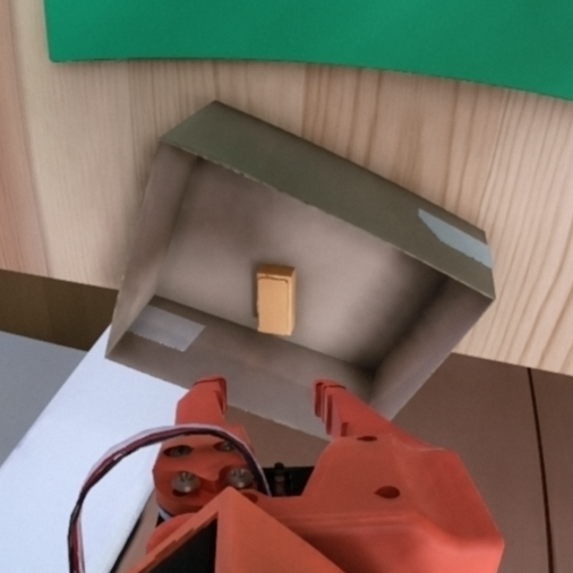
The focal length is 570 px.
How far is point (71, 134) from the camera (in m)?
0.253
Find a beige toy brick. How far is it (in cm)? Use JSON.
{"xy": [272, 288], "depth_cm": 25.4}
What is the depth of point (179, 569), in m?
0.075
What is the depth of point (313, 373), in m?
0.270
